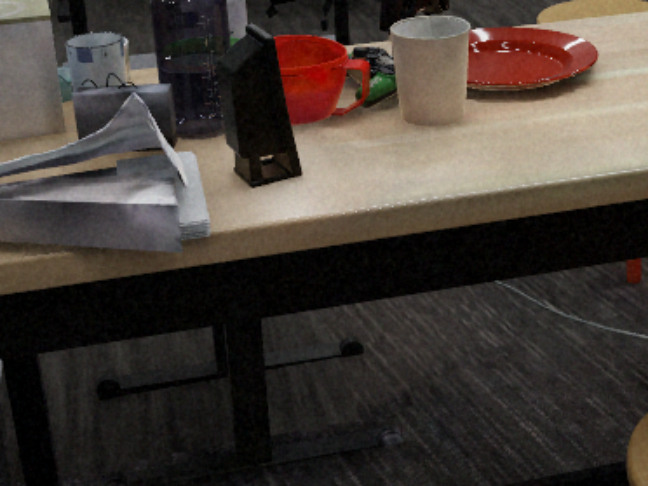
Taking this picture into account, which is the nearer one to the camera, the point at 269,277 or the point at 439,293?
the point at 269,277

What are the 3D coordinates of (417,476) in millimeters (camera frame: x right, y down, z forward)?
(188, 469, 2458)

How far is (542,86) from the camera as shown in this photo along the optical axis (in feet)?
5.235

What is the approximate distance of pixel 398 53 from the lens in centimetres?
145.7

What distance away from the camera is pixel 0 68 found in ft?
4.867

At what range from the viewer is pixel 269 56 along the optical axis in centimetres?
129.0

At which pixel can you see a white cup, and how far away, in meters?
(429, 60), 1.435 meters

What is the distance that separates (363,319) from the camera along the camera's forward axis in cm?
303.5

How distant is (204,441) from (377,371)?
44.0 cm

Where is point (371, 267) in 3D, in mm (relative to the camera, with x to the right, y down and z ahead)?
(52, 26, 1318)

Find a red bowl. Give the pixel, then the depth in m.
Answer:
[303,82], 1.472 m

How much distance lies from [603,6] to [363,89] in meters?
1.738

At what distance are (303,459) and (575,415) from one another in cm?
58.9

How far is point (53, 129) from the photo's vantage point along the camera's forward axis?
1.533 meters

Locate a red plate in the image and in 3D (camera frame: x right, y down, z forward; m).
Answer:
(516, 72), at (0.264, -0.234, 1.640)

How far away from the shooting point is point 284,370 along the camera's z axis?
2856 millimetres

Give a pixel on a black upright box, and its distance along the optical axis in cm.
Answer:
[251, 84], 129.9 cm

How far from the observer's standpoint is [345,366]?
284.7 centimetres

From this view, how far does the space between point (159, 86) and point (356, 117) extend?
0.253 m

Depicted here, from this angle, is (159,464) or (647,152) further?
(159,464)

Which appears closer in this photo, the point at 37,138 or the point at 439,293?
the point at 37,138
